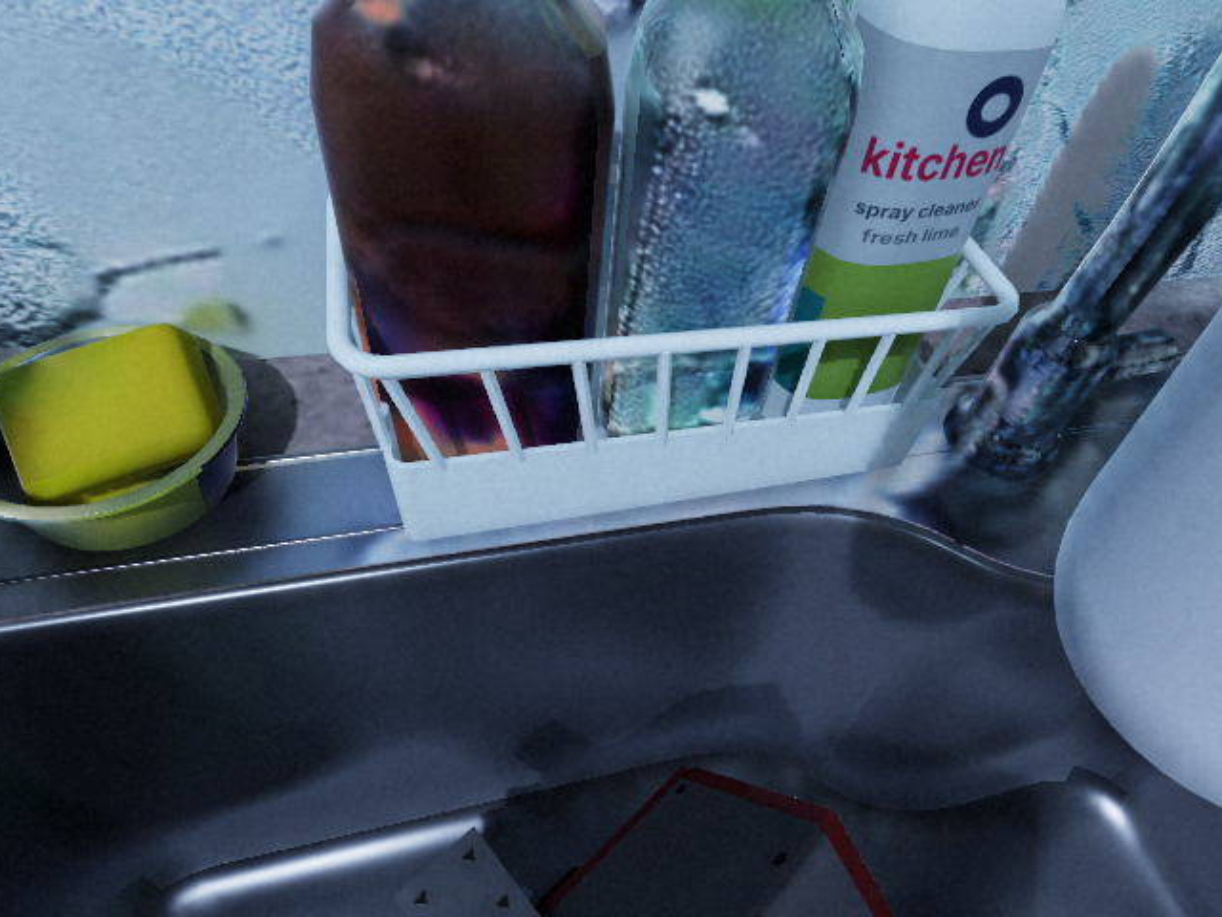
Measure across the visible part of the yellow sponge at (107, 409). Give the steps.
Real size ≈ 4.5 cm
Opposite edges: (86, 345), (130, 479)
Size in pixels = √((130 - 86)² + (479 - 345)²) = 141 px
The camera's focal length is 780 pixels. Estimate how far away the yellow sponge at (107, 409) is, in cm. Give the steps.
Depth = focal length × real size / size in pixels = 780 × 4.5 / 141 = 24.9 cm
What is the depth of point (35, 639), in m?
0.24
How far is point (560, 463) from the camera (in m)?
0.26
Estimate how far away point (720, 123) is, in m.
0.21
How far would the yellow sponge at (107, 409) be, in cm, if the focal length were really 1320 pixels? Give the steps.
Depth = focal length × real size / size in pixels = 1320 × 4.5 / 141 = 42.1 cm
